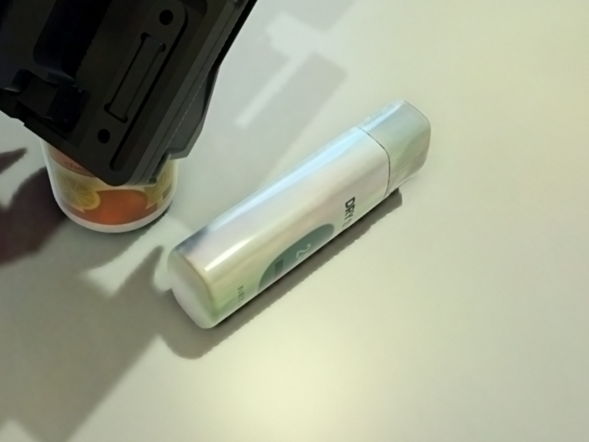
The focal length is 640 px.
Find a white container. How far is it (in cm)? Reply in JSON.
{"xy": [262, 236], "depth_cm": 22.5}
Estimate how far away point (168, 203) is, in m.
0.275
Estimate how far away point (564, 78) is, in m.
0.340
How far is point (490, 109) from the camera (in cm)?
32.5
